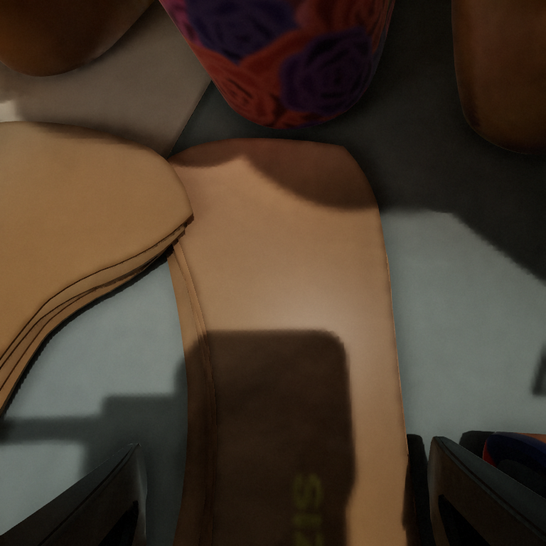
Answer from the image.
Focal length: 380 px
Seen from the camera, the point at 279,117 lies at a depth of 117 millimeters.
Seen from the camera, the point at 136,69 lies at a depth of 135 millimeters.
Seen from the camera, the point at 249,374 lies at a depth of 103 millimeters.
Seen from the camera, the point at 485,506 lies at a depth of 66 millimeters.
